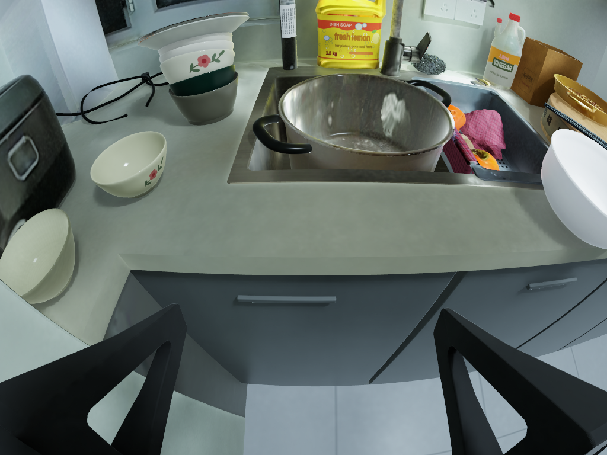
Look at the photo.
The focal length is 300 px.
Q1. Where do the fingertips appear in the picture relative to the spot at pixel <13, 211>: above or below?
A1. Below

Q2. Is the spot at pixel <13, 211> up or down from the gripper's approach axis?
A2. Down

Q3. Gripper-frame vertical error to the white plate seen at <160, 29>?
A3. 18.1 centimetres up

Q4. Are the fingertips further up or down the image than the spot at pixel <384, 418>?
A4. Up

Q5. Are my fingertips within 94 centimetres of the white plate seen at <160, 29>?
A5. Yes

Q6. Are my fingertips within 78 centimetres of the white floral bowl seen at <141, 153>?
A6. Yes

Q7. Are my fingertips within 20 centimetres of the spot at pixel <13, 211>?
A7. No

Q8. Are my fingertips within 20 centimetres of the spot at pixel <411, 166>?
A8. No

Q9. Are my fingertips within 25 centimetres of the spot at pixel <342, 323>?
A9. No

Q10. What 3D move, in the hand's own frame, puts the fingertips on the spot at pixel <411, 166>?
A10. 13.9 centimetres right, 2.7 centimetres down, 31.9 centimetres forward

